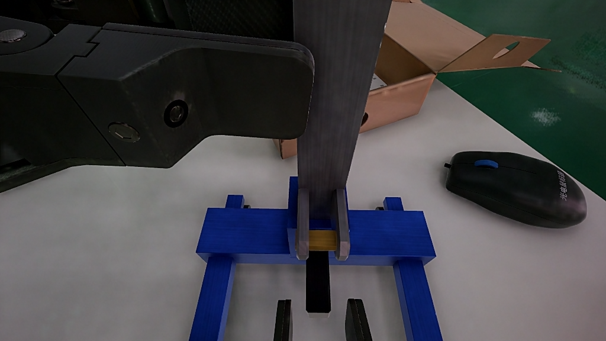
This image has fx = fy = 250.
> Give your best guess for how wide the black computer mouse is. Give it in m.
0.057 metres
